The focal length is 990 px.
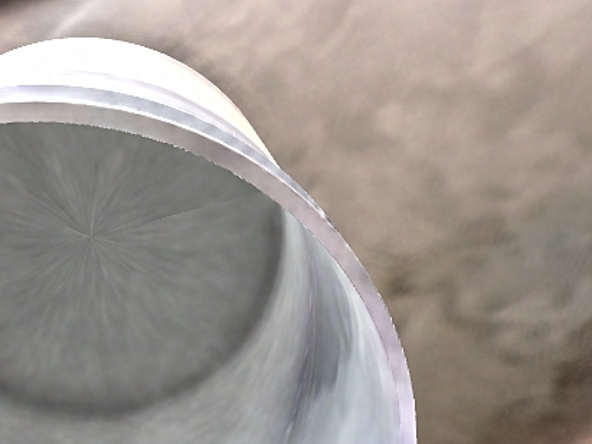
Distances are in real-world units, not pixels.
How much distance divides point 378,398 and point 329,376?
0.064 m

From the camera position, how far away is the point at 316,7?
425mm

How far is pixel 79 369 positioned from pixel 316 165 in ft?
0.458

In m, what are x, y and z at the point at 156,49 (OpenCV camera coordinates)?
(-0.059, -0.073, 0.422)

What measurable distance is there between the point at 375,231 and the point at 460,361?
9.1 centimetres

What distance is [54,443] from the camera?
0.410 m

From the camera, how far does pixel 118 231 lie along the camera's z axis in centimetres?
42.6

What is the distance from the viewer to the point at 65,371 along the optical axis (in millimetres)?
438

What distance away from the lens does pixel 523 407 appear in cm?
53.5

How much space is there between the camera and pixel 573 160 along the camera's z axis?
0.458m

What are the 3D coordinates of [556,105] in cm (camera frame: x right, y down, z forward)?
(11.4, -5.1, 44.7)

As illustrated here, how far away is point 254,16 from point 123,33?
0.183ft

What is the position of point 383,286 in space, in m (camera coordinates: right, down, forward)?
(0.041, 0.030, 0.461)

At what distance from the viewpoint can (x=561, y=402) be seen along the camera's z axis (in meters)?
0.546

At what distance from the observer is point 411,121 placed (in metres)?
0.438

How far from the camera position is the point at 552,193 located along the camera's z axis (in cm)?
46.2

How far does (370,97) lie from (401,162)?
0.032 m

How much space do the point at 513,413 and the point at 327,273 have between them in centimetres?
26.0
